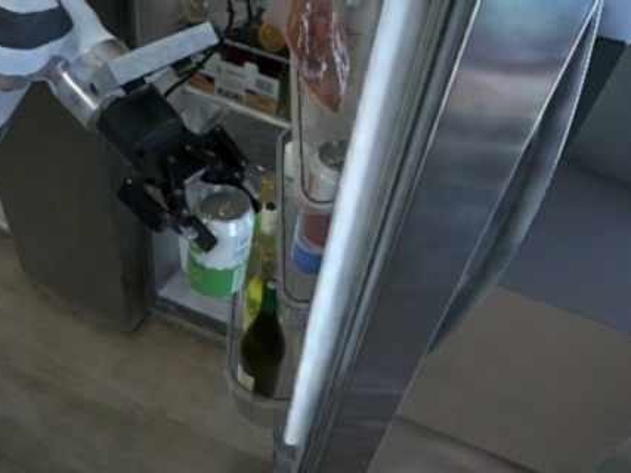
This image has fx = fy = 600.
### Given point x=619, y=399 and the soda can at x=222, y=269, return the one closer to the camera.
the soda can at x=222, y=269

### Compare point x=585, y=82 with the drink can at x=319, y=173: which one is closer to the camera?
the drink can at x=319, y=173

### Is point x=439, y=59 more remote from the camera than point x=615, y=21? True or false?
false

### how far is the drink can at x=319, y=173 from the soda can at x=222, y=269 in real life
~146 millimeters

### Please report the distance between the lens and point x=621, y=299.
~1342 millimeters

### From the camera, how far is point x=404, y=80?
~535 millimeters

